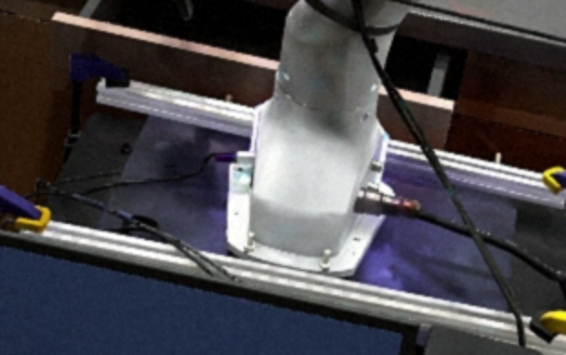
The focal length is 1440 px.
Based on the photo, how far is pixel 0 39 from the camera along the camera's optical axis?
2.02m

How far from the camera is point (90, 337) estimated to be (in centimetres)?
103.7

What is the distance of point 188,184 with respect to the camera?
1609 mm

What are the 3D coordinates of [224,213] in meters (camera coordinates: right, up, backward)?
(-0.063, -0.039, -1.577)

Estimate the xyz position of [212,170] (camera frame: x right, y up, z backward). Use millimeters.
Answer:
(-80, 8, -1634)

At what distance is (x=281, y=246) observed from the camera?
150.4 cm

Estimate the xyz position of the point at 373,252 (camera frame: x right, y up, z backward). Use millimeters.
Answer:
(98, -80, -1556)

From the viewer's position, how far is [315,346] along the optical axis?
3.322 feet

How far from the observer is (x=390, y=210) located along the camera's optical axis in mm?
1515

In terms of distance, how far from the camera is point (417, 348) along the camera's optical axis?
1.46 meters

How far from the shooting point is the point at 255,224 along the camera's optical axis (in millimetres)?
1505

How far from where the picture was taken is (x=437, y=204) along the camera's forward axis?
1.63 m
